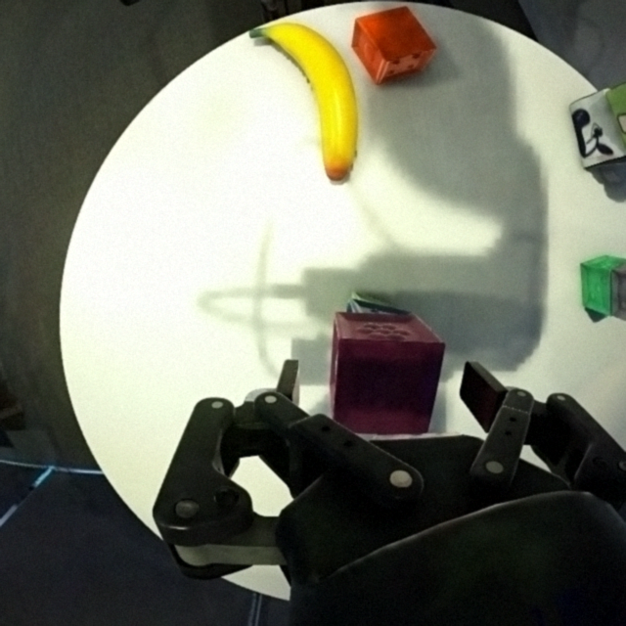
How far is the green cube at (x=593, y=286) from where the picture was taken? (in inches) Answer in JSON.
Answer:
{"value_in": 10.8}
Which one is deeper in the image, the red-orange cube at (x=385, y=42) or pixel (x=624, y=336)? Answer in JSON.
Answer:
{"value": "pixel (x=624, y=336)"}
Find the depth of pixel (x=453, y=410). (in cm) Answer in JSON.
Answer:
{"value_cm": 33.5}
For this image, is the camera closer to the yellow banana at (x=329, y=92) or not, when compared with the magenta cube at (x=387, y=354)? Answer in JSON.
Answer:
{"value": false}
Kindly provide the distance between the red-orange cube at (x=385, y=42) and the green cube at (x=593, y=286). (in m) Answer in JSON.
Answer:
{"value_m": 0.341}
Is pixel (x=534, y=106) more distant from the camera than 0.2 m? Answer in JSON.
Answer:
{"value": true}
